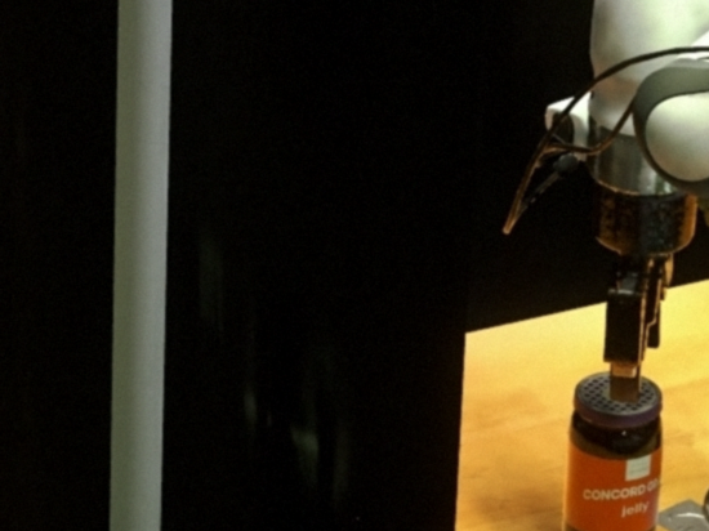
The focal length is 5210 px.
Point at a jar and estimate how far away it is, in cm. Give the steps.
Position in the image: (600, 504)
Edges: (564, 484), (659, 491)
Size in pixels = √((659 − 564)² + (491 − 484)²) = 95 px
Real size ≈ 7.1 cm
Depth = focal length × real size ÷ size in pixels = 5210 × 7.1 ÷ 95 = 389.4 cm
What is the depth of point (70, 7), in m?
3.257
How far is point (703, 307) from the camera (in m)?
4.257
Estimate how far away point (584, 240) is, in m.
4.570
